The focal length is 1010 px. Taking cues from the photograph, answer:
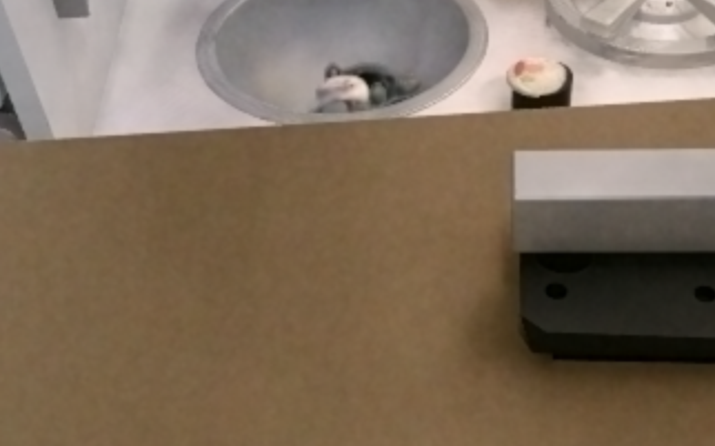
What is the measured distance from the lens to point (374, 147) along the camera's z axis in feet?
1.138

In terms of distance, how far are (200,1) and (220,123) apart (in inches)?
4.66

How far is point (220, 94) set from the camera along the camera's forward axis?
0.540m

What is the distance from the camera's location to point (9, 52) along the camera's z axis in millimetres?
436

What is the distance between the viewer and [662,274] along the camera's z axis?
0.893 feet

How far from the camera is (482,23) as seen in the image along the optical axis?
1.874 ft

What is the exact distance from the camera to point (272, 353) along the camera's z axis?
0.285m

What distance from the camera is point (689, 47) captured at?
526 mm

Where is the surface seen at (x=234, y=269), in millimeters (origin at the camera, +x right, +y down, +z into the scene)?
(-37, 14, 310)

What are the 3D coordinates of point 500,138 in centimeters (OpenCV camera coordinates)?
(4.9, -2.9, 34.5)

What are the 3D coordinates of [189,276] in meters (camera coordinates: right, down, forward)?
(-0.050, 0.016, 0.310)

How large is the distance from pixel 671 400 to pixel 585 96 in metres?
0.283

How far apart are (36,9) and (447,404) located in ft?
0.948

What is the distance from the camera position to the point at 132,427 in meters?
0.271

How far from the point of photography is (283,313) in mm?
295

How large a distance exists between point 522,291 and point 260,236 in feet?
0.296
